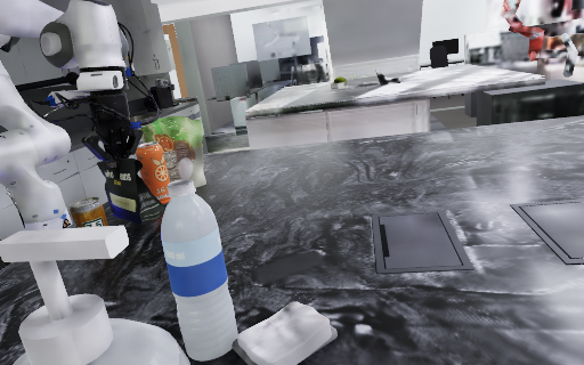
true distance the small water bottle at (209, 288) to the black packet at (136, 200):
490 millimeters.
true distance the white rectangular block at (289, 333) to the large pump bottle at (45, 334):
323 millimeters.
true distance the spot at (210, 291) to the table flap lid at (408, 232):
395 millimeters.
true distance the spot at (119, 227) to the spot at (88, 211):
683 millimeters.
true distance the spot at (49, 227) to the spot at (108, 193):
361 millimeters.
true distance the spot at (15, 103) to the spot at (25, 329):
1140 millimeters.
